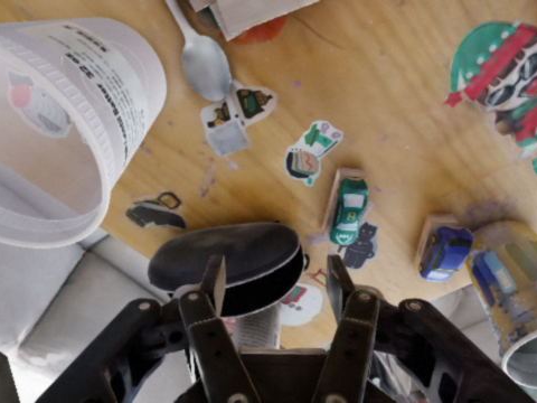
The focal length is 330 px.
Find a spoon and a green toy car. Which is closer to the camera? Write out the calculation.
Spoon: at (204, 71), depth ≈ 25.3 cm
Green toy car: at (348, 203), depth ≈ 28.5 cm
Comparison: 25.3 < 28.5
Closer: spoon
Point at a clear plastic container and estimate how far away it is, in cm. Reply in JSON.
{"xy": [39, 133], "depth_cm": 23.9}
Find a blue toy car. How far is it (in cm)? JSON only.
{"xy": [452, 254], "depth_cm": 30.5}
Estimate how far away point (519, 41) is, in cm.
23.1
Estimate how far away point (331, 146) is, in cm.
28.9
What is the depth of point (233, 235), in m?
0.306
